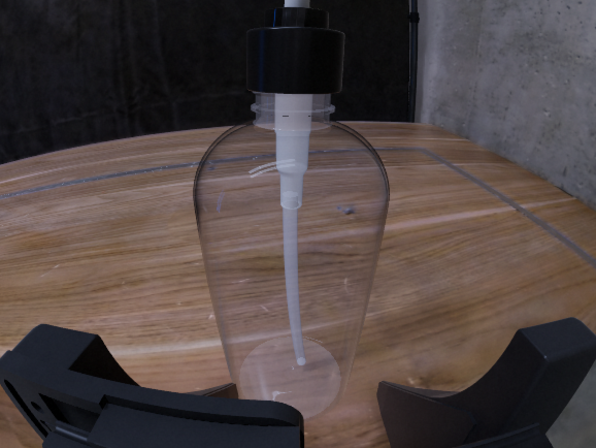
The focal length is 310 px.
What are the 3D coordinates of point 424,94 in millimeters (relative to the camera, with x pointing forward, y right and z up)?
(879, 400, 412)

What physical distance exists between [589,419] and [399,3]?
115.7 cm

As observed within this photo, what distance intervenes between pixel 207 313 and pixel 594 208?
65.9cm

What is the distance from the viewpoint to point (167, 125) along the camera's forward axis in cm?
68.9

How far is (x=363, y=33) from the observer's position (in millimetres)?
729

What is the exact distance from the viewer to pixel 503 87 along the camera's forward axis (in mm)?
577

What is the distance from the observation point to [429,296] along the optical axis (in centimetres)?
23.6

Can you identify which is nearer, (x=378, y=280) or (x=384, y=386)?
(x=384, y=386)

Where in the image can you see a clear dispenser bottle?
(279, 277)

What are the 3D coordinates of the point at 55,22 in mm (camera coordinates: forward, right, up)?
(465, -573, 470)

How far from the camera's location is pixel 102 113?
1.999ft

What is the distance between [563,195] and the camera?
0.44 metres

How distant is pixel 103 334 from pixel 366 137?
61.1 cm

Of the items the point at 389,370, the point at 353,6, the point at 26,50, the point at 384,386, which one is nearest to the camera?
the point at 384,386

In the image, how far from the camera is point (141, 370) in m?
0.17

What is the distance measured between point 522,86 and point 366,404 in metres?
0.72

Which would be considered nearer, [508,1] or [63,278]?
[63,278]

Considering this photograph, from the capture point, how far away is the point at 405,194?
40.4 cm
